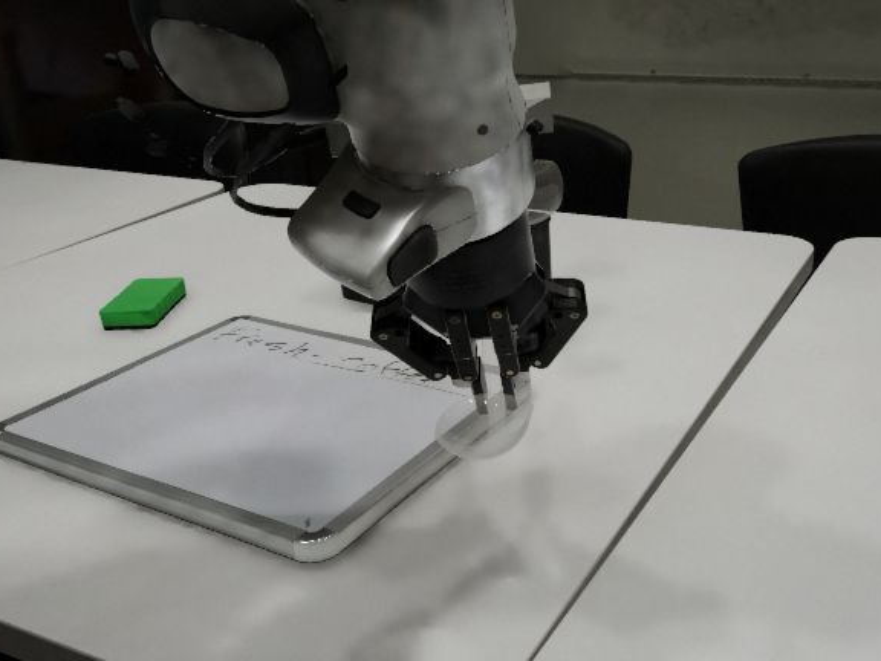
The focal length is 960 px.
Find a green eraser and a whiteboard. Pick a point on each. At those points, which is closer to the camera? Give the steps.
Green eraser: at (155, 297), depth: about 102.2 cm
Whiteboard: at (263, 470), depth: about 70.3 cm
Comparison: 70.3 < 102.2
Closer: whiteboard
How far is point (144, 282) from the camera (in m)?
1.07
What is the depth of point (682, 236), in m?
1.24
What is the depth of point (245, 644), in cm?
55.1
